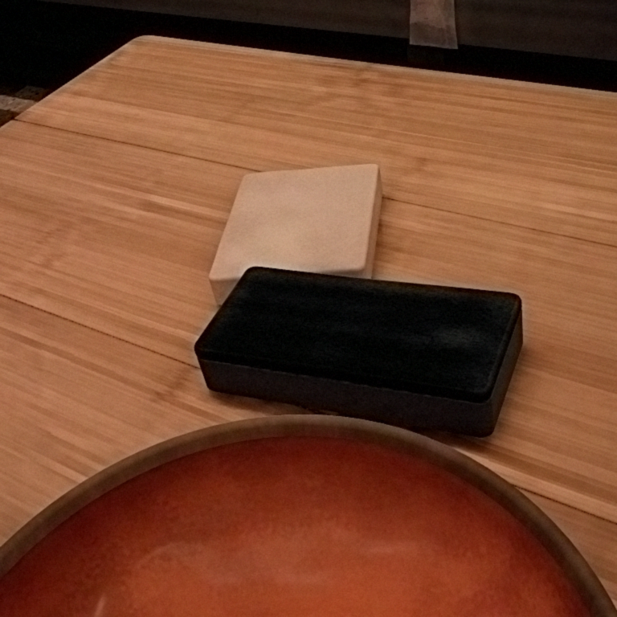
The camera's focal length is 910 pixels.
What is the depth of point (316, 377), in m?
0.37
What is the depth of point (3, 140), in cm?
64.4
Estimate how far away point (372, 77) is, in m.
0.62
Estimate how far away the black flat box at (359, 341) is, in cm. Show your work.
Actual span ≈ 13.3 cm
Opposite edges: (213, 316), (514, 368)
Span in the image = sqrt((514 - 213)^2 + (368 - 316)^2) = 305 px
Distance = focal length * actual span / span in the image = 910 * 13.3 / 305 = 39.7 cm
